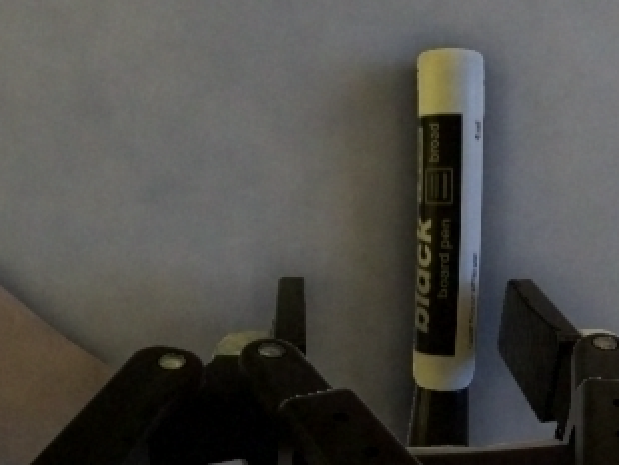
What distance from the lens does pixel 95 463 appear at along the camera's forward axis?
3.35 inches

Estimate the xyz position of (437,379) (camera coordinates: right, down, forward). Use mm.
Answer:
(34, 40, 170)

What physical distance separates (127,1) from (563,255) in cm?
15.2

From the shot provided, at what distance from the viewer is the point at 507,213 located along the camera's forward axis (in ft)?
0.609

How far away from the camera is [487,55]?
183mm

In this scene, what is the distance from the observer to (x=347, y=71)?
7.19 inches

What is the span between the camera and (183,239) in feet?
0.605

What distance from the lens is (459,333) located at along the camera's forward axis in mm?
169

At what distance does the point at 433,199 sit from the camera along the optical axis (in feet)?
0.555

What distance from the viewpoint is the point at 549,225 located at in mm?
186

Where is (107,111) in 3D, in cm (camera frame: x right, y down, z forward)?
(-5.9, -3.4, 18.2)

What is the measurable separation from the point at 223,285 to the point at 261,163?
0.037 meters

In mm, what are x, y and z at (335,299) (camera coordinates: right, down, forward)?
(7, 19, 186)

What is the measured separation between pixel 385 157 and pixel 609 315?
0.284 ft

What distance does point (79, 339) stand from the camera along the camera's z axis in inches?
7.30
